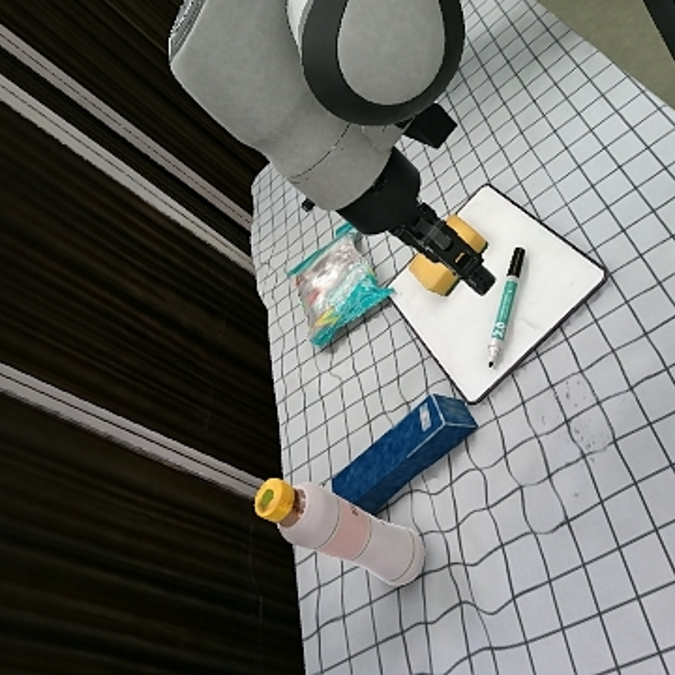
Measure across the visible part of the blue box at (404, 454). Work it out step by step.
Actual size: about 6.3 cm
Edges: (386, 433), (419, 472)
Size in the image = sqrt((419 - 386)^2 + (472 - 433)^2) = 51 px
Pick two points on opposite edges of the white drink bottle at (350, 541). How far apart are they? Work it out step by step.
Actual size: about 5.3 cm
Edges: (343, 560), (363, 512)
Size in the image = sqrt((363 - 343)^2 + (560 - 512)^2) = 52 px
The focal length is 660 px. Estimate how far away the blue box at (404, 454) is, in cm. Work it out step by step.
Distance from the camera = focal length * actual size / size in the image = 660 * 6.3 / 51 = 81.5 cm
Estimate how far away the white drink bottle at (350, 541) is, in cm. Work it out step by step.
Distance from the camera = focal length * actual size / size in the image = 660 * 5.3 / 52 = 67.3 cm
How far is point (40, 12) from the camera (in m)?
1.606
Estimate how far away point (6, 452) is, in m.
0.773
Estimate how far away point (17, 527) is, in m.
0.742
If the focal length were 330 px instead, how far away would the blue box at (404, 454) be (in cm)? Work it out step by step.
Distance from the camera = focal length * actual size / size in the image = 330 * 6.3 / 51 = 40.8 cm
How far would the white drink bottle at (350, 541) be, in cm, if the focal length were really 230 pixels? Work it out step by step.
Distance from the camera = focal length * actual size / size in the image = 230 * 5.3 / 52 = 23.4 cm
